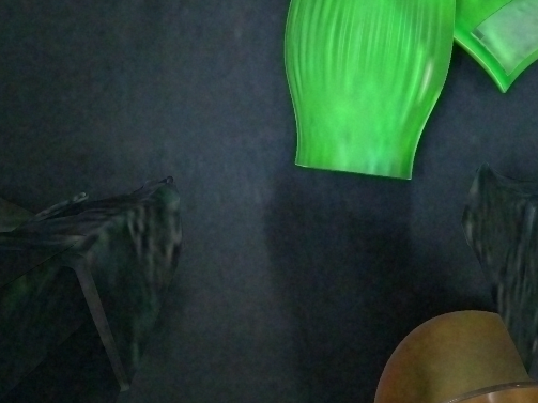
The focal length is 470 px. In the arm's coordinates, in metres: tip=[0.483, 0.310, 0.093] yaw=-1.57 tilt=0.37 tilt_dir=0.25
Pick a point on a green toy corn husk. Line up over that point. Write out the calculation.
Green toy corn husk: at (395, 72)
Spot straight below the gripper: (331, 165)
Gap right in the picture ~ 0.013 m
Gap up in the picture ~ 0.021 m
Picture right, in the arm's axes = (cos(yaw), sin(yaw)) = (cos(-1.57), sin(-1.57)) = (0.001, -1.000)
Picture up, in the arm's axes = (-sin(yaw), cos(yaw)) = (1.000, 0.001)
Move = gap right * picture right + gap up * picture up = 0.013 * (0.001, -1.000) + 0.021 * (1.000, 0.001) = (0.021, -0.013) m
Target = tip + move = (0.483, 0.310) + (0.021, -0.013) = (0.504, 0.297) m
Distance to move = sqrt(0.021**2 + (-0.013)**2) = 0.025 m
Lined up before the move (within 0.02 m)? 0.025 >= 0.02, so no
